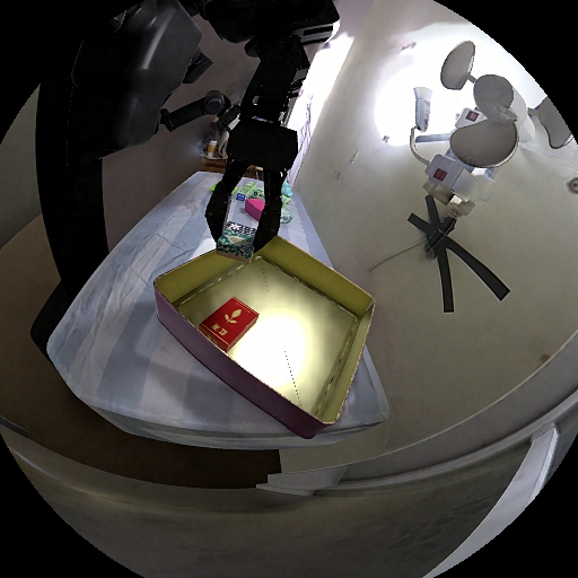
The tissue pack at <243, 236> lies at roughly 321mm from the camera.
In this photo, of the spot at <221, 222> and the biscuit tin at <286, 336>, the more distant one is the biscuit tin at <286, 336>.
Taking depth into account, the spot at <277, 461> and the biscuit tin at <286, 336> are 745mm apart.
